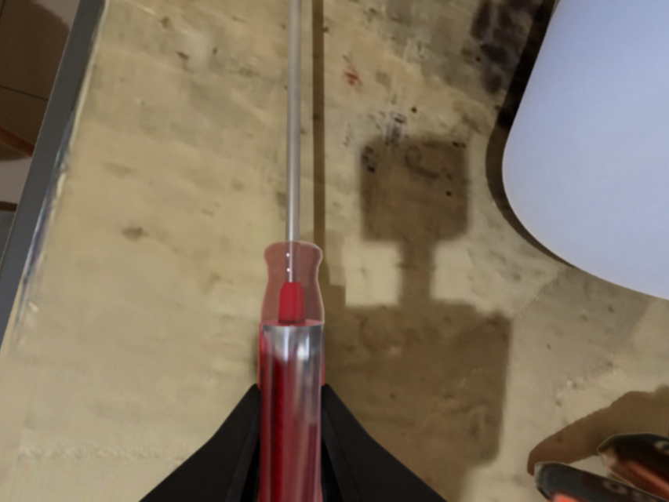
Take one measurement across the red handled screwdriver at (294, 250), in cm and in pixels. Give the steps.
True size ≈ 1.8 cm
Edge pixels: (262, 250), (321, 250)
Size in the image = 321 - 262 = 59 px
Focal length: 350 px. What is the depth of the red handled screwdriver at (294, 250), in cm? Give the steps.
Distance = focal length * true size / size in the image = 350 * 1.8 / 59 = 10.7 cm
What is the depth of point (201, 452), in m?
0.067
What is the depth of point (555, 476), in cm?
14.8
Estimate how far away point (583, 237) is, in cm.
11.4
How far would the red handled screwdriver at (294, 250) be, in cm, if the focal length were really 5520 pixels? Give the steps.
Distance = focal length * true size / size in the image = 5520 * 1.8 / 59 = 168.4 cm
